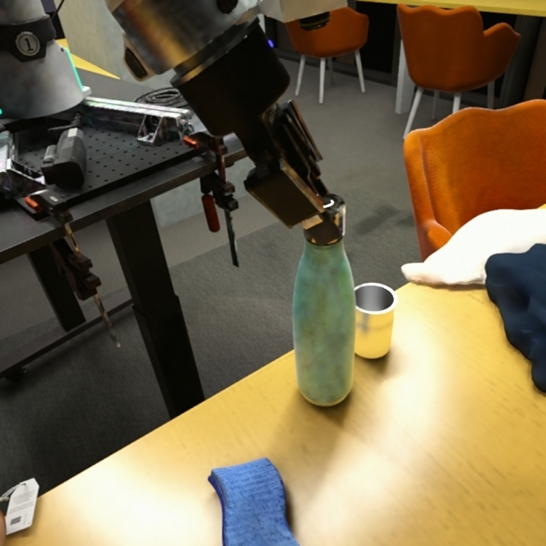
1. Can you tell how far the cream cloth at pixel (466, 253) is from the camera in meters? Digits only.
0.749
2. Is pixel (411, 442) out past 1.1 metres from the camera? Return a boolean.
false
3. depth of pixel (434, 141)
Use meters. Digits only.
1.090
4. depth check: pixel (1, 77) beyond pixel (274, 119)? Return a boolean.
true
